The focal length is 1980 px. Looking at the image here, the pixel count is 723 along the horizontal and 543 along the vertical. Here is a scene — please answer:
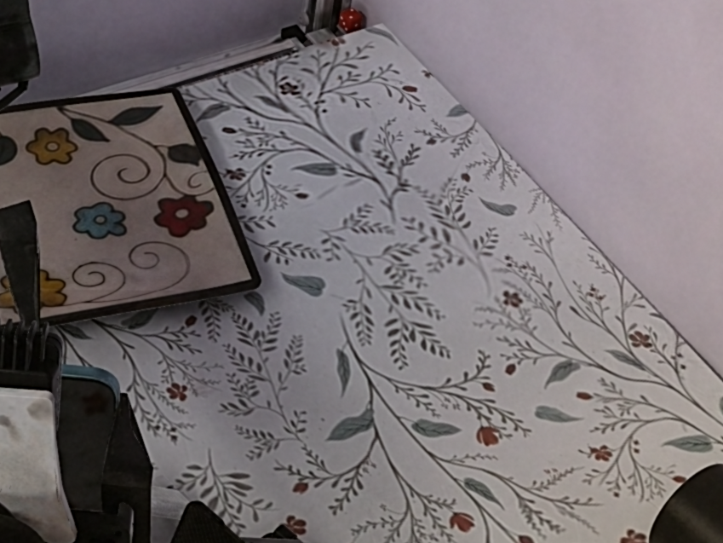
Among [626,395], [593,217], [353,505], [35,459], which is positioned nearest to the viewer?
[35,459]

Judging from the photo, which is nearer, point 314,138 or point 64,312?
point 64,312

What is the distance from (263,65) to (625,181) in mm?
315

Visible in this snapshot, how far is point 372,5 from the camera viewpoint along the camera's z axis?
1583 millimetres

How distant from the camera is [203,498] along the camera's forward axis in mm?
1222

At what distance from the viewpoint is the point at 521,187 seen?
1.458 m

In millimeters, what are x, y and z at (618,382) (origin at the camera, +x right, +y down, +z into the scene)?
(173, 74, 1330)

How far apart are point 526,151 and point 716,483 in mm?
370

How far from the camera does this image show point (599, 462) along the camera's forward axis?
127.8 centimetres

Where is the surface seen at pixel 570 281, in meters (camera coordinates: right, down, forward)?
(0.147, 0.007, 1.393)

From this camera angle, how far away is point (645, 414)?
131.2cm

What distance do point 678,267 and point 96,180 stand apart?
1.346ft

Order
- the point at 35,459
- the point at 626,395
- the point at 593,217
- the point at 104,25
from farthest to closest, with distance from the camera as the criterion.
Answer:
the point at 104,25, the point at 593,217, the point at 626,395, the point at 35,459

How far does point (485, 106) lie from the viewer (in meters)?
1.491

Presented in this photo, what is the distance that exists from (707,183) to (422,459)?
10.23 inches

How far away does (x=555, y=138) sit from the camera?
56.17 inches

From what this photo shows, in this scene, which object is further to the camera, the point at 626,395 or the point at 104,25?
the point at 104,25

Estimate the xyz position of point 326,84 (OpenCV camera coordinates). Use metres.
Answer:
(-0.027, -0.143, 1.516)

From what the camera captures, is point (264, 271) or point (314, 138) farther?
point (314, 138)

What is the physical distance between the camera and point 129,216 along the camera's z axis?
4.515 feet

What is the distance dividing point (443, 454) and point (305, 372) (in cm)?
10.9

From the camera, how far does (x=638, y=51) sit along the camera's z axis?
1.312 meters
